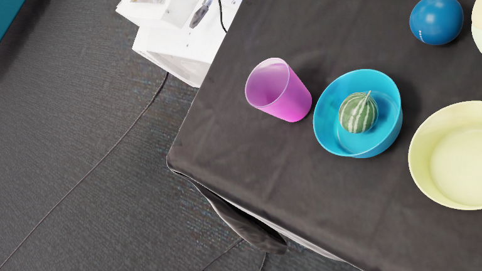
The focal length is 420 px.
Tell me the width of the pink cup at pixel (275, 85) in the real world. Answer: 7.0 cm
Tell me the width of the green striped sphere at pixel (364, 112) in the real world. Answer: 5.0 cm
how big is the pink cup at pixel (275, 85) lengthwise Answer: 10.3 cm
